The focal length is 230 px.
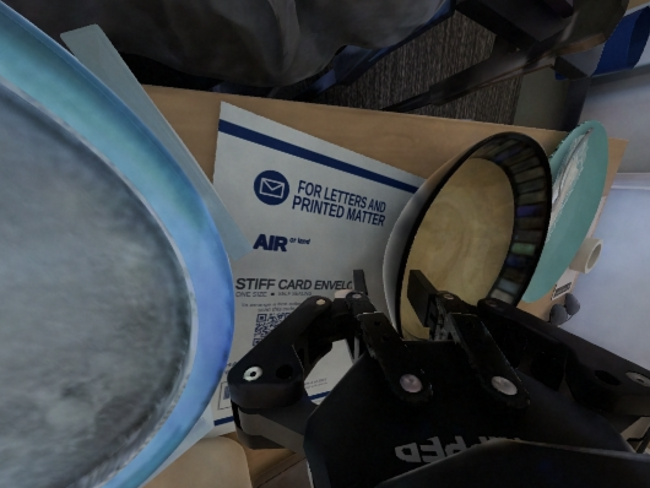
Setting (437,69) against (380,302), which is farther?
(437,69)

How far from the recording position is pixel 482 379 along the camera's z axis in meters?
0.061

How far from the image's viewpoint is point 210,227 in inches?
2.88

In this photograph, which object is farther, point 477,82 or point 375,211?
point 477,82

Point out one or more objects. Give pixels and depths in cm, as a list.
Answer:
- sunglasses (561,312): 47.2 cm

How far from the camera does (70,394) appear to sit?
75mm

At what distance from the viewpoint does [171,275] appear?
8.0cm

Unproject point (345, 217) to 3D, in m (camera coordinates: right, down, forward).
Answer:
(0.018, -0.019, 0.186)

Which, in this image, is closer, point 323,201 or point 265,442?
point 265,442

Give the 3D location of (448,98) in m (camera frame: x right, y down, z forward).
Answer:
(0.177, -0.202, 0.336)

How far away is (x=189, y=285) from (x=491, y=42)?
179.3 centimetres

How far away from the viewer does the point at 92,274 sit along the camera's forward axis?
7.1 cm

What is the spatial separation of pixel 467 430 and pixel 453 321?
0.133 ft

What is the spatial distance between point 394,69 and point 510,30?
3.070 feet

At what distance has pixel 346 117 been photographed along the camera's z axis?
17.0 cm

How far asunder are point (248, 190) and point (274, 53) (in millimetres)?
92

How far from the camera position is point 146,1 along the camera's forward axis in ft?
0.435

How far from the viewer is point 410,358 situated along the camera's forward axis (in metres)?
0.069
